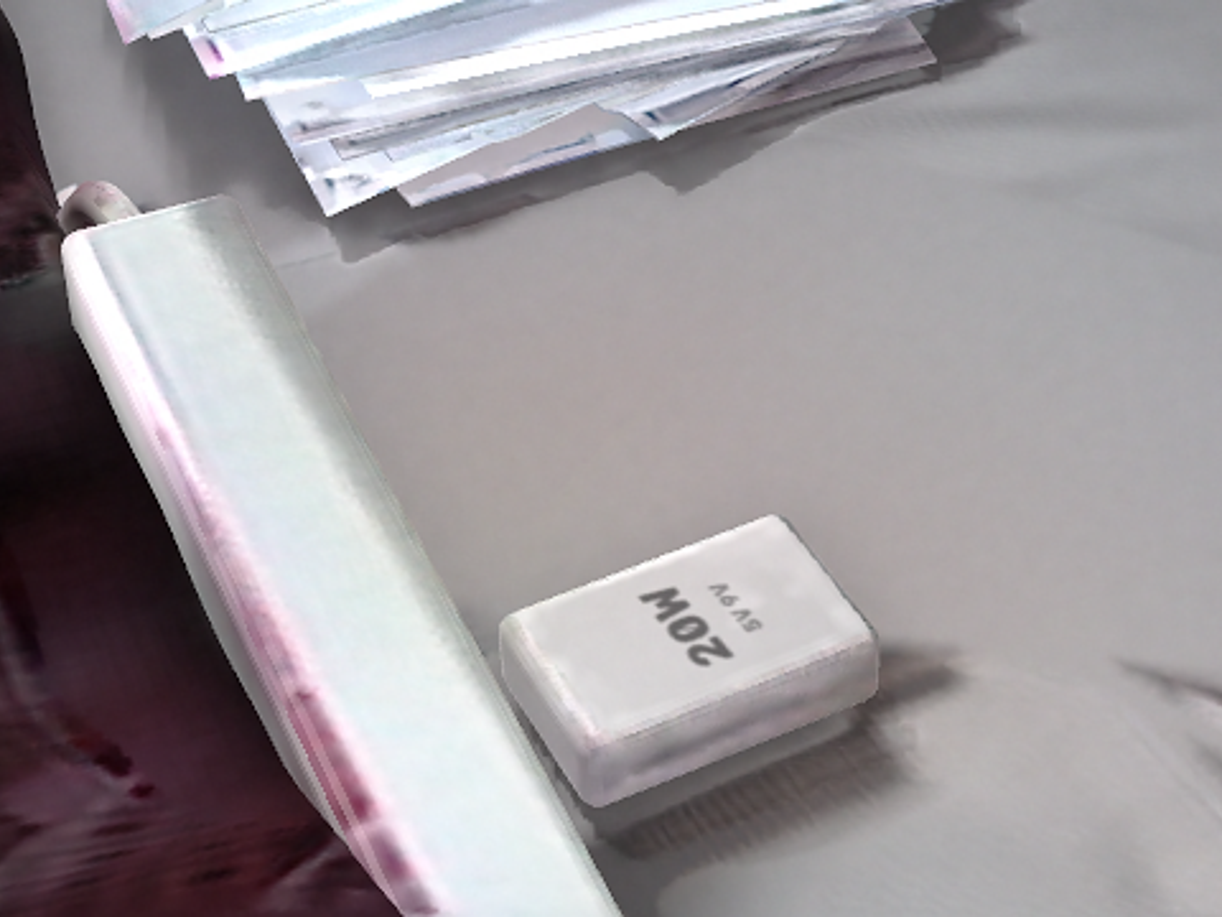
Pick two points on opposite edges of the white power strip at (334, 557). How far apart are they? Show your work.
Physical size ≈ 4.0 cm
Edge pixels: (211, 624), (409, 518)
Size in the image = √((409 - 211)² + (624 - 518)²) = 225 px
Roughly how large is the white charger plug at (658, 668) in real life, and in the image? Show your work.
Physical size ≈ 6.0 cm
Edge pixels: (529, 720), (847, 593)
Size in the image = √((847 - 529)² + (720 - 593)²) = 342 px
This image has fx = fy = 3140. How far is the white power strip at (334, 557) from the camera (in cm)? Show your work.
Distance from the camera = focal length · physical size / size in the image = 3140 · 4.0 / 225 = 55.8 cm
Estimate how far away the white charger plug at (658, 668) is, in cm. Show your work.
Distance from the camera = focal length · physical size / size in the image = 3140 · 6.0 / 342 = 55.1 cm
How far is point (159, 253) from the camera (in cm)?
60.6
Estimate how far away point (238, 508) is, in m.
0.558
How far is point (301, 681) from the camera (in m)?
0.529
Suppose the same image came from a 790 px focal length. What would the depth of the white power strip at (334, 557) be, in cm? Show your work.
Distance from the camera = focal length · physical size / size in the image = 790 · 4.0 / 225 = 14.0 cm
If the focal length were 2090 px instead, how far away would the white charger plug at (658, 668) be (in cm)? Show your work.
Distance from the camera = focal length · physical size / size in the image = 2090 · 6.0 / 342 = 36.7 cm
